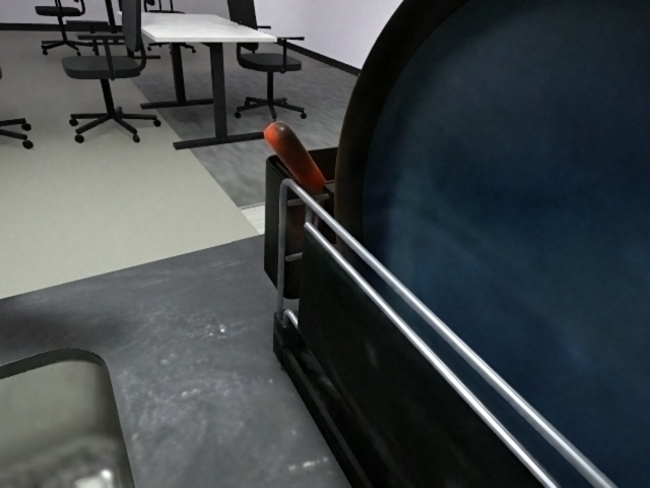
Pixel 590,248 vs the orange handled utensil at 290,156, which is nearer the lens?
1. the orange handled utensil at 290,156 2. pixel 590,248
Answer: 2. pixel 590,248
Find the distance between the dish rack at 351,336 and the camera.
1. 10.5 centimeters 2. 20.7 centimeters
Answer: 2. 20.7 centimeters
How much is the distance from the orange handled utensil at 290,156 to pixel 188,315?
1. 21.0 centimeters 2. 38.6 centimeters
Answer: 1. 21.0 centimeters
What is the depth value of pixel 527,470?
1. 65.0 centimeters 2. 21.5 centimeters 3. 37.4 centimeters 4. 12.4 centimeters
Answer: 4. 12.4 centimeters
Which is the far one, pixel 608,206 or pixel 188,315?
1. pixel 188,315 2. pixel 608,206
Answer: 1. pixel 188,315
